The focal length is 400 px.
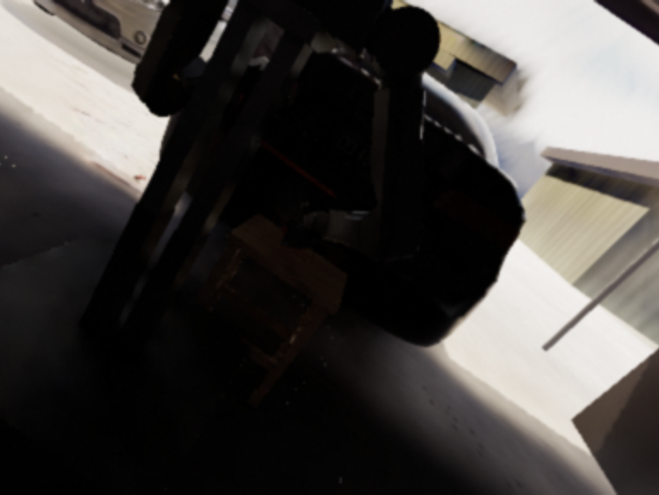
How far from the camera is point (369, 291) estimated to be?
1600 mm

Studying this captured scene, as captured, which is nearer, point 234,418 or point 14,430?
point 14,430

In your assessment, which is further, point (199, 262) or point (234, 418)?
point (199, 262)

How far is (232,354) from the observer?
1135 mm

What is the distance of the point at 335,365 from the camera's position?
1893 millimetres

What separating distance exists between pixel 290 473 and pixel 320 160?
3.599ft

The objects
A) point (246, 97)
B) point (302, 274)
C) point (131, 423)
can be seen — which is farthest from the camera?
point (246, 97)

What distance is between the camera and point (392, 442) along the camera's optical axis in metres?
1.680

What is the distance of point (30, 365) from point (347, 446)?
111.6 centimetres

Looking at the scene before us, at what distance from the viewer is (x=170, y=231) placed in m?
1.983

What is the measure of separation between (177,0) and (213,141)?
29.81 inches

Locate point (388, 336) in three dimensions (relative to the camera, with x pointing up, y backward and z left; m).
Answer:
(-0.543, -2.507, -0.360)

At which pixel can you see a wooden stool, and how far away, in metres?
[302, 277], 1.231 metres

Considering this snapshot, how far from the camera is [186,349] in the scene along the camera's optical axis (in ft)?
3.420

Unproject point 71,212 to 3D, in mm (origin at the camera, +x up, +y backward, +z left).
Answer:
(149, -1630, 1095)

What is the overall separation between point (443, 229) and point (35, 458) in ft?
4.639

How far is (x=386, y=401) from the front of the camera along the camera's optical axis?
190.7cm

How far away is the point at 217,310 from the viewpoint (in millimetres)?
1690
